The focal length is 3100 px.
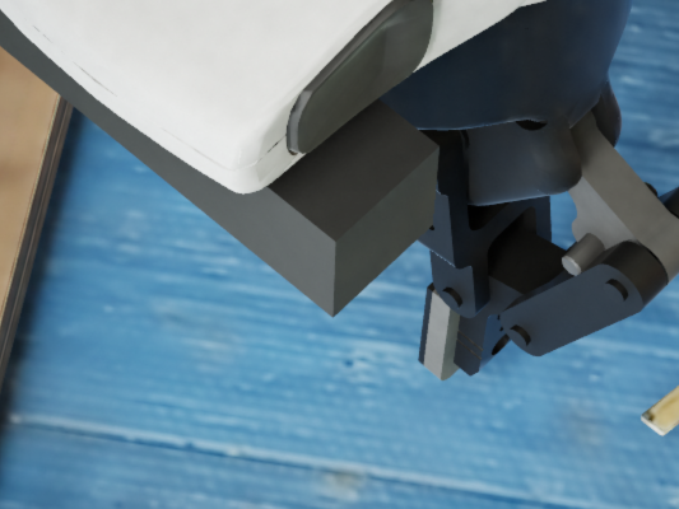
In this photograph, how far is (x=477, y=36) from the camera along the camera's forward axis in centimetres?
53.6

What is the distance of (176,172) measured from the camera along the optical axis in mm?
526

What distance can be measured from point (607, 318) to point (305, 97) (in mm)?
133

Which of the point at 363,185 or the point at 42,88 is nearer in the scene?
the point at 363,185

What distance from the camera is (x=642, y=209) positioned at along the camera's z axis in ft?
1.928

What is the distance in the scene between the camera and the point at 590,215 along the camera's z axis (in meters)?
0.593

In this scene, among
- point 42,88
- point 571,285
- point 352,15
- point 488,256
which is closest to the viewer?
point 352,15

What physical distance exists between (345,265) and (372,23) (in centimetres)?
4.4

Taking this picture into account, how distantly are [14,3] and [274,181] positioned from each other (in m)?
0.051

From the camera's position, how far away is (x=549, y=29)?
542mm

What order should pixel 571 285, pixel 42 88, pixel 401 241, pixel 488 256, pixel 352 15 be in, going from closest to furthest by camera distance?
pixel 352 15
pixel 401 241
pixel 571 285
pixel 488 256
pixel 42 88

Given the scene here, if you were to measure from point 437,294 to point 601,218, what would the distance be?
6.9 centimetres

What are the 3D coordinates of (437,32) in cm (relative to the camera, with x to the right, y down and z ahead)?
(1.6, -3.6, 50.5)

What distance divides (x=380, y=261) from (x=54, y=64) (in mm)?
67

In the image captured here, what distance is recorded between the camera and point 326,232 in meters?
0.498

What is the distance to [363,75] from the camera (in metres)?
0.499

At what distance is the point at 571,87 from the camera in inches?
22.23

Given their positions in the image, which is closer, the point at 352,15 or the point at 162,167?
the point at 352,15

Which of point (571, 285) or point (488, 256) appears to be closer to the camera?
point (571, 285)

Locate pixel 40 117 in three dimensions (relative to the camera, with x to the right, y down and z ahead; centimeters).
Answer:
(-7.1, -3.3, 73.7)

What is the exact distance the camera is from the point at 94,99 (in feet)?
1.740

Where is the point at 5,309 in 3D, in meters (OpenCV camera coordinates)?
(-0.077, 0.013, 0.715)

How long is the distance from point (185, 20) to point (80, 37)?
1.8 centimetres
